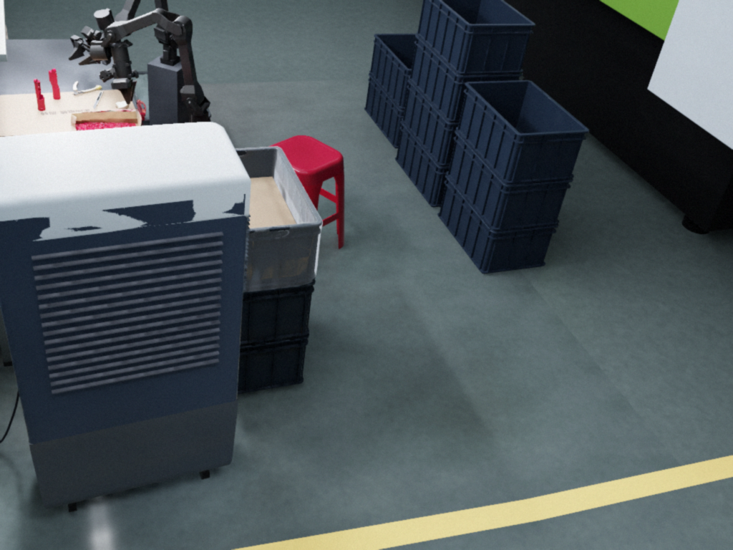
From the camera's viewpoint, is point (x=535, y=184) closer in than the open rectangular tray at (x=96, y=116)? no
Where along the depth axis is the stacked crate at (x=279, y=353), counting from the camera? It's 2.96 m away.
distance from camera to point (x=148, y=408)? That's 2.32 m.
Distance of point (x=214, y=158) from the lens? Close to 2.00 m.
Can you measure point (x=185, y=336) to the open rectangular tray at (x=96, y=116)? That's roughly 1.11 m.
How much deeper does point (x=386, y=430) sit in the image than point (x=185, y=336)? Depth difference is 0.78 m.
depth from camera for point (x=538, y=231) Roughly 3.81 m.
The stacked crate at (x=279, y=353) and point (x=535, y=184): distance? About 1.44 m.
